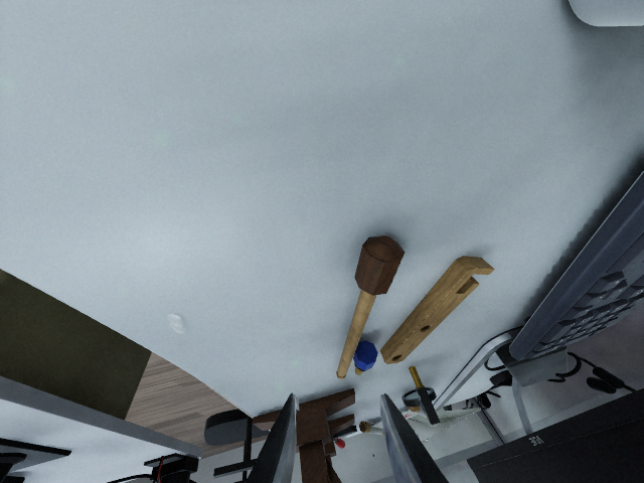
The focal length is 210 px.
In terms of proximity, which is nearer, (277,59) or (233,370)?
(277,59)

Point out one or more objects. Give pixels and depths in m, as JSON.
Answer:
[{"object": "side bar", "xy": [410, 331], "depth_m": 0.179}, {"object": "dark brown wooden support", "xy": [323, 469], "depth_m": 0.217}, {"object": "magnifier", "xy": [427, 396], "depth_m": 0.243}, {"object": "wooden rod", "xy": [383, 265], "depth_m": 0.102}, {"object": "black keyboard", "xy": [619, 290], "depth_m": 0.170}, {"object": "blue handled peg", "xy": [362, 360], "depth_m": 0.177}]

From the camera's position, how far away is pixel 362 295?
130mm

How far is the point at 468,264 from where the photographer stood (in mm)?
140

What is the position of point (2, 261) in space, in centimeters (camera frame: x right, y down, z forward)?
(-12.6, 0.8, 8.4)

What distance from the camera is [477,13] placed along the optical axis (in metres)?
0.068

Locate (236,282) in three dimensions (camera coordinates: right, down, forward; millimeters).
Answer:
(-47, 22, 117)

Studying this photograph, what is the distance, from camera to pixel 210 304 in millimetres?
124

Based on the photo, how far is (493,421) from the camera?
623mm

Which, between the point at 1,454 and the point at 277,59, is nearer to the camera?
the point at 277,59

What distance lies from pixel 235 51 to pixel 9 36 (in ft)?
0.172

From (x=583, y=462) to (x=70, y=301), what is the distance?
482mm

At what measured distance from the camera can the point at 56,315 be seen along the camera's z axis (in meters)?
0.363

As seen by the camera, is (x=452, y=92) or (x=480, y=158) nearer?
(x=452, y=92)

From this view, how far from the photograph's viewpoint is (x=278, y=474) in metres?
0.067

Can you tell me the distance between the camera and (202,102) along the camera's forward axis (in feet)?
0.221

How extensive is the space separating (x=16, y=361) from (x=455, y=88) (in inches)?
22.95

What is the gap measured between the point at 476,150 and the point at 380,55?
0.063 m
